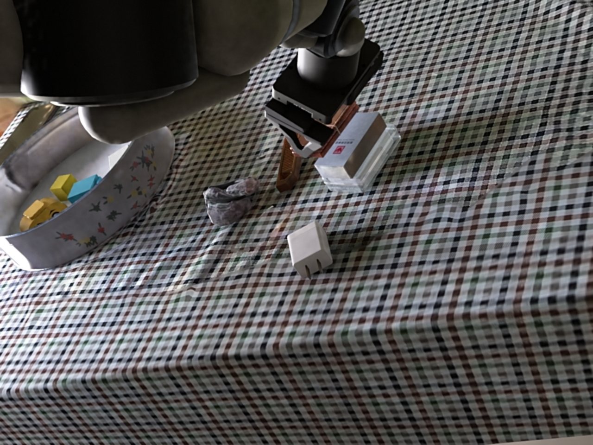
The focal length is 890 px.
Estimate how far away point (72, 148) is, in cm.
133.6
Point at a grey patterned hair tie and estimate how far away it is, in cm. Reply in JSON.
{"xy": [232, 199], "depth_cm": 100.1}
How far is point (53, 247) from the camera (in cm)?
111.2
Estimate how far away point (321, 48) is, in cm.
73.4
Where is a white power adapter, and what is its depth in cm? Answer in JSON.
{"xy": [309, 238], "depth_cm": 88.0}
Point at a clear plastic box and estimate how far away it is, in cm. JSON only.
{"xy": [354, 184], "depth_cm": 91.8}
